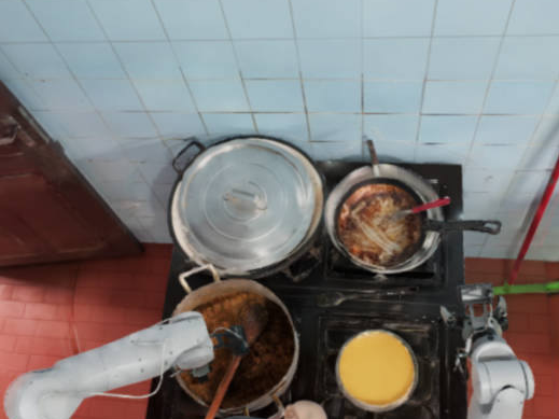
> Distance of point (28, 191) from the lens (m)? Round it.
around 2.2 meters
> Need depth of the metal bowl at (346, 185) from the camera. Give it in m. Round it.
around 1.7 meters
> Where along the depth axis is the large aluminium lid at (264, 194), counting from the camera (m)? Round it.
around 1.8 meters
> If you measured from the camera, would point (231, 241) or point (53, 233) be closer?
point (231, 241)
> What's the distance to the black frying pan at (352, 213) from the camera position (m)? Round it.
around 1.7 meters
